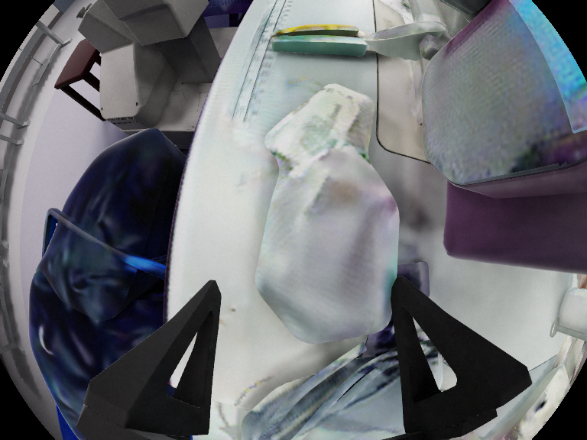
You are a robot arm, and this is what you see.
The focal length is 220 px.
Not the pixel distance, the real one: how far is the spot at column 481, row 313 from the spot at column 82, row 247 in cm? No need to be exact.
57 cm
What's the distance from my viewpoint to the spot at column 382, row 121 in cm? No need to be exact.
14 cm
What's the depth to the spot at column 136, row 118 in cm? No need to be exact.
52 cm
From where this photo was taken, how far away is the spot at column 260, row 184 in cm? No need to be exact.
14 cm
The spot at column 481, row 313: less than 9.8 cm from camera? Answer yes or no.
No
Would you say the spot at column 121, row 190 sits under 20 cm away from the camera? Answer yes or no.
No
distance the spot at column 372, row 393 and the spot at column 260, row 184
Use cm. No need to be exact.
16 cm
